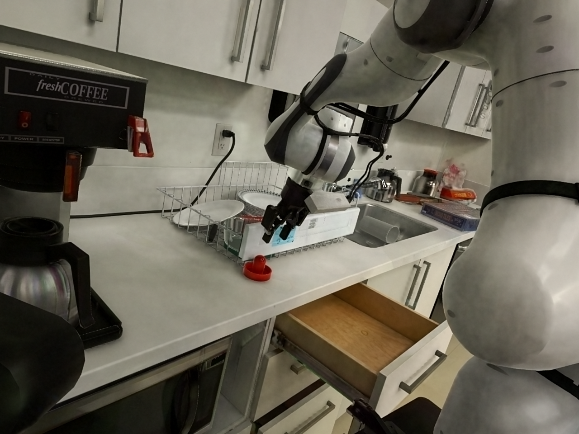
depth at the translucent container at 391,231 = 212 cm
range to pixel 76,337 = 13 cm
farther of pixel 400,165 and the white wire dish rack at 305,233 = Pixel 400,165
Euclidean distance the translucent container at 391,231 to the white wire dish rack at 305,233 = 102 cm
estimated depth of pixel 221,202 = 141 cm
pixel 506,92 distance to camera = 38 cm
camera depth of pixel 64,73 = 51 cm
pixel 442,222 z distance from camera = 215 cm
